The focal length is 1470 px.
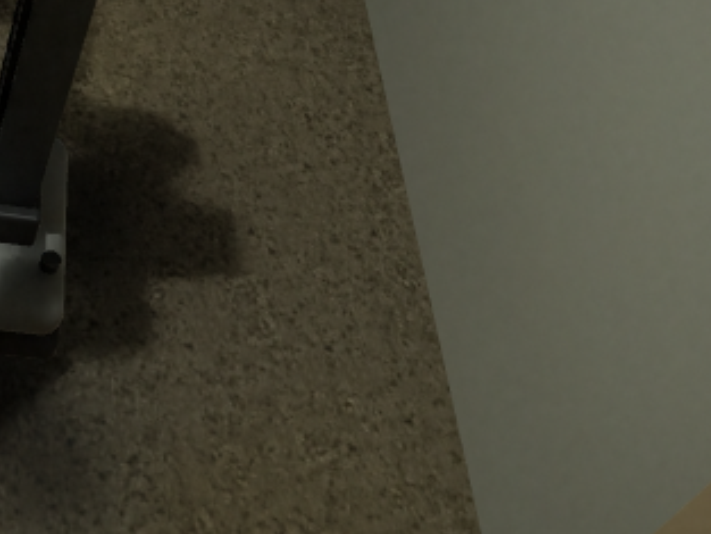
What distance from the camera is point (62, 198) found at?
116.41 inches

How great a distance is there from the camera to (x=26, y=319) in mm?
2771

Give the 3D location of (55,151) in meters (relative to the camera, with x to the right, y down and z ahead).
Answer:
(-0.620, -0.239, 3.011)

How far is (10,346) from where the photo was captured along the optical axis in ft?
9.253

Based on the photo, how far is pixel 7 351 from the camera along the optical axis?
283.1 cm

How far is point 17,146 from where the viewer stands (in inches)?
104.14

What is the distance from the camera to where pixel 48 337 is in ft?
9.320

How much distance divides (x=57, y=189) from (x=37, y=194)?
0.643 feet

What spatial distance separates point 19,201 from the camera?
9.089 feet

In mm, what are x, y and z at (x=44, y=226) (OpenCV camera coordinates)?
(-617, -81, 2886)

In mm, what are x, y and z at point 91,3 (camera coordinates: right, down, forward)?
(-432, -431, 2383)

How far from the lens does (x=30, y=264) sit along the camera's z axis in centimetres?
282.0

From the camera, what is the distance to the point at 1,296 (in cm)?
275.5
